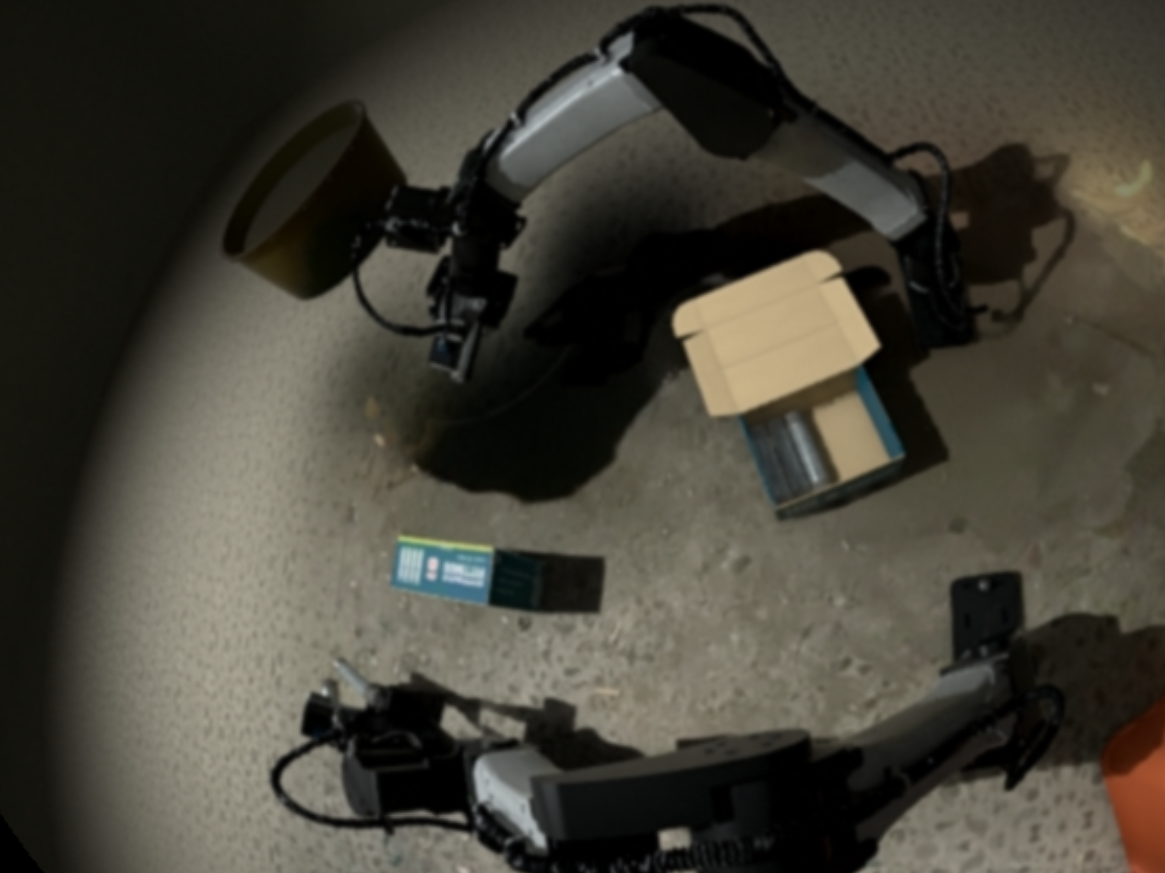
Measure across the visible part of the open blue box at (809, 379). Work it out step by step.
Physical span ~ 16.7 cm
Endpoints: (727, 415), (874, 352)
Span in pixels = sqrt((874 - 727)**2 + (415 - 352)**2) = 160 px
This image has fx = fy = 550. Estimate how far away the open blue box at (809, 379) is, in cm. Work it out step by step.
Distance from the camera = focal length * physical span / span in pixels = 550 * 16.7 / 160 = 57.4 cm
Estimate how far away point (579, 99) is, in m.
0.391
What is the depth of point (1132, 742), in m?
0.300
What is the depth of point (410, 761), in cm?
33.0
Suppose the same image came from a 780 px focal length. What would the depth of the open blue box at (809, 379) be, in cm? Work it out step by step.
Distance from the camera = focal length * physical span / span in pixels = 780 * 16.7 / 160 = 81.4 cm
